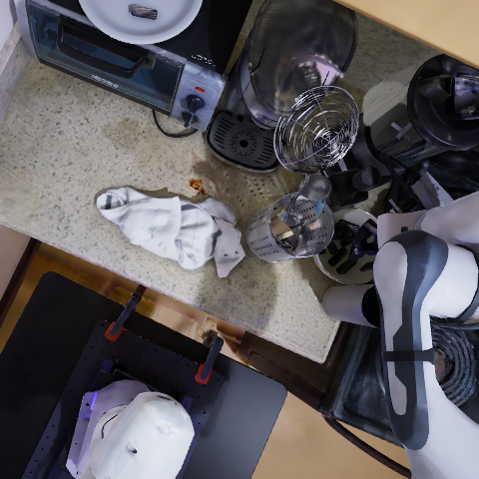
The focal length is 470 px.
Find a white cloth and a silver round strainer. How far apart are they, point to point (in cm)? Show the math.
White cloth: pixel (150, 219), depth ≈ 94.3 cm
Silver round strainer: pixel (354, 110), depth ≈ 73.8 cm
Offset across the image ≈ 37.3 cm
Depth offset = 94.3 - 73.8 = 20.5 cm
Distance = √(offset across the image² + depth offset²) = √(37.3² + 20.5²) = 42.6 cm
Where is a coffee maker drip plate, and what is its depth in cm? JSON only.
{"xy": [255, 133], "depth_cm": 101.6}
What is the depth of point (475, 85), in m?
0.72
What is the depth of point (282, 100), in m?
0.72
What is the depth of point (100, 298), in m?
1.03
